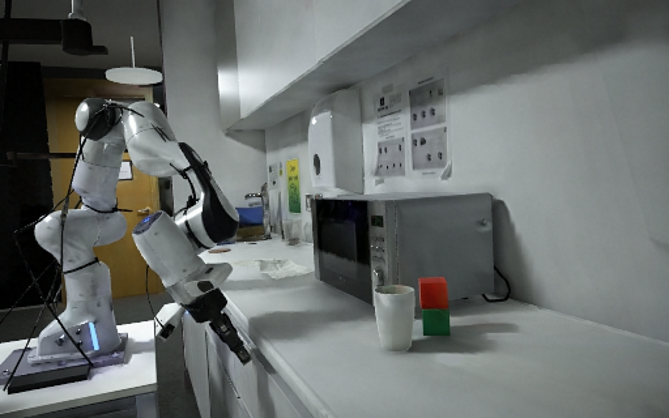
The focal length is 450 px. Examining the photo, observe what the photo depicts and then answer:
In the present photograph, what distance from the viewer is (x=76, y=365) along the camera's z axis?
1.149 m

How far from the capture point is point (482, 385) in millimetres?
633

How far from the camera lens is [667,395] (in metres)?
0.580

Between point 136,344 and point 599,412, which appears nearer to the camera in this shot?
point 599,412

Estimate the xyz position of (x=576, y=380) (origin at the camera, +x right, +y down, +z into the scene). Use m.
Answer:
(0.340, 0.241, 0.634)

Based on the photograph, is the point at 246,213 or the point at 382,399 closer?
the point at 382,399

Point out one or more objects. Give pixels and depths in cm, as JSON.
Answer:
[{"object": "green block", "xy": [431, 325], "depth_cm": 84.2}, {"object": "base cabinet door", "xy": [204, 359], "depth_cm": 184.9}, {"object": "white cup", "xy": [392, 301], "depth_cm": 76.0}, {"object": "red block", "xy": [431, 299], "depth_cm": 84.4}, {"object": "wall cabinet door", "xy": [281, 21], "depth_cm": 155.4}]

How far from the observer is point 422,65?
1.308 m

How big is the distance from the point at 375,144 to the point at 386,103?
152 millimetres

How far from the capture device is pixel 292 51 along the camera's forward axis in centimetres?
147.8

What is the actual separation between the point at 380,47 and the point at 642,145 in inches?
28.10

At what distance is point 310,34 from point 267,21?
473 mm

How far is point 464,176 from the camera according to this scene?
117.5 cm

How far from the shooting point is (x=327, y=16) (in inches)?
46.90

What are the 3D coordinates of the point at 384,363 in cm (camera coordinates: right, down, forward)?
(8.1, 24.9, 72.8)

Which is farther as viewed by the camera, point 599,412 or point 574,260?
point 574,260

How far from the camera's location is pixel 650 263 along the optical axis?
76.1cm

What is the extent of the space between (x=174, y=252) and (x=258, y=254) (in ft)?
3.855
